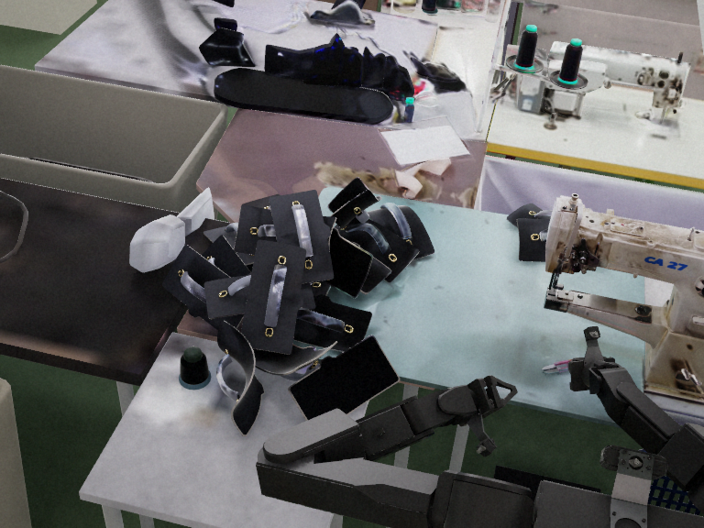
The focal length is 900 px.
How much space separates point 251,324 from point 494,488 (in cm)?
86.3

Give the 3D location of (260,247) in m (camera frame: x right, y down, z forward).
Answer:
(-0.212, -0.039, 2.087)

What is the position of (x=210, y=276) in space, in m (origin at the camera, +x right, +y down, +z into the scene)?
(-0.344, 0.030, 2.181)

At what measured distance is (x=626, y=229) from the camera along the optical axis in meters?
1.922

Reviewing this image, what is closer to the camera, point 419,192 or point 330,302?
point 330,302

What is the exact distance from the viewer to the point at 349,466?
4.847 feet

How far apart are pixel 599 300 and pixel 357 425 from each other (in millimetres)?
797

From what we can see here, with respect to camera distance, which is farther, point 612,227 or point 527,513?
point 612,227

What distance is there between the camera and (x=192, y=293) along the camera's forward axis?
2138 millimetres

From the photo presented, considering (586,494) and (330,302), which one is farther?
(330,302)

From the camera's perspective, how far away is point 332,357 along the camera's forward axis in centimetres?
200.0

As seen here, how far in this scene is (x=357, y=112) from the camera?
2.945m

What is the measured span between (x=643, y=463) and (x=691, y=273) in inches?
27.54

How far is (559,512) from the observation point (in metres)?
1.314

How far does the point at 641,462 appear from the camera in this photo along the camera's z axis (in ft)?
4.406

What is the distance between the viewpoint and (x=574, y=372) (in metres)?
1.934

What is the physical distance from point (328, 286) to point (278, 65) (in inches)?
46.48
